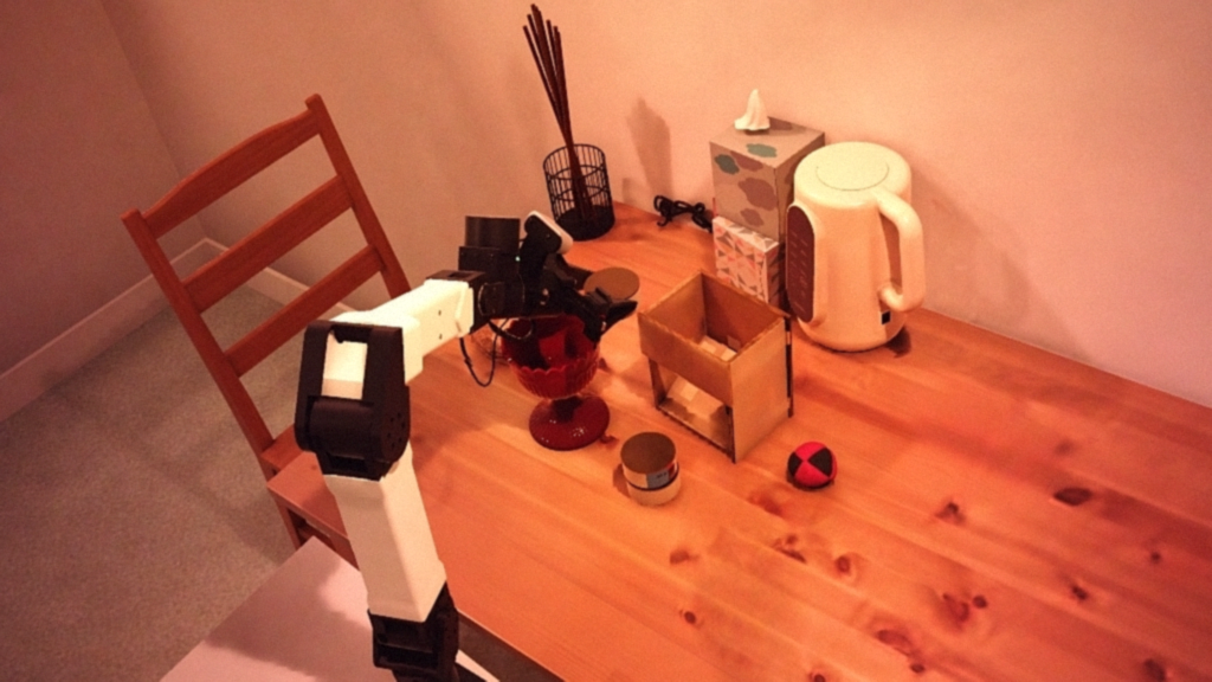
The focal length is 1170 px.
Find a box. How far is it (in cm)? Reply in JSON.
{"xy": [721, 360], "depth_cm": 137.1}
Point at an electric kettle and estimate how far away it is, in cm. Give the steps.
Pixel: (874, 219)
Opposite edges: (856, 142), (856, 352)
Size in the image = 352 - 142 = 210 px
True size: about 28.1 cm
Depth = focal length * true size / size in the image = 1170 * 28.1 / 210 = 156.6 cm
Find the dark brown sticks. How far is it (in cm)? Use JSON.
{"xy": [545, 55], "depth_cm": 171.7}
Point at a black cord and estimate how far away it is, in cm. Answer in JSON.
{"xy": [688, 207], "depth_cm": 183.4}
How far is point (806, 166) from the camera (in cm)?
149.9
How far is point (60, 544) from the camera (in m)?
2.559
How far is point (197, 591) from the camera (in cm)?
240.8
